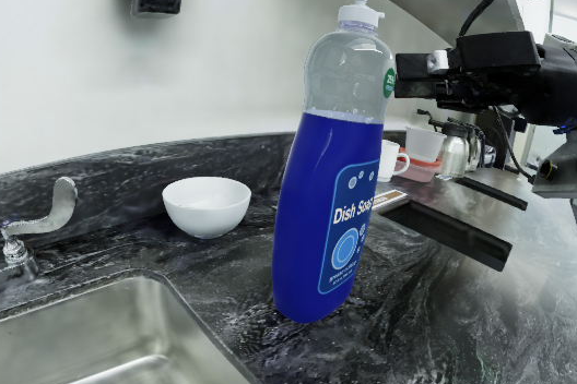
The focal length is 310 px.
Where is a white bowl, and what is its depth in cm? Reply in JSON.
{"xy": [214, 214], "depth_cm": 34.9}
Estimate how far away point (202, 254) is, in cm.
35.2
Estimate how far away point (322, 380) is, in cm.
21.7
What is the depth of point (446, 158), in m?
0.84
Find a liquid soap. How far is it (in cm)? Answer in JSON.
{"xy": [336, 70], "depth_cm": 18.2}
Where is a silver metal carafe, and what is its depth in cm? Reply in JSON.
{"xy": [458, 152], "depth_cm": 82.6}
